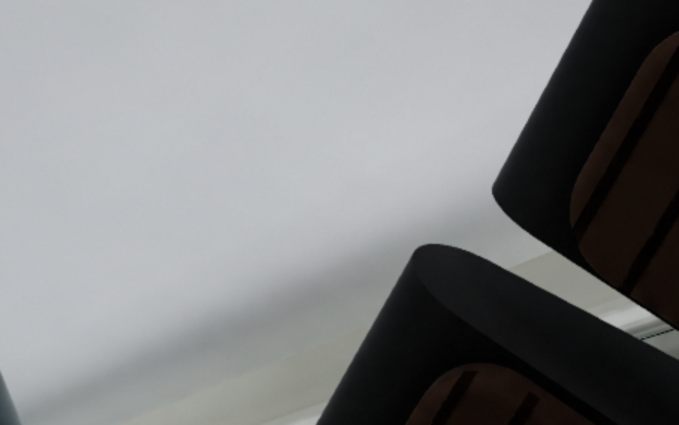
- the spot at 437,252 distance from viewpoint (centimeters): 7.9
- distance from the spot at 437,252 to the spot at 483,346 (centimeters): 1.0
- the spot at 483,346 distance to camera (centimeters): 7.1
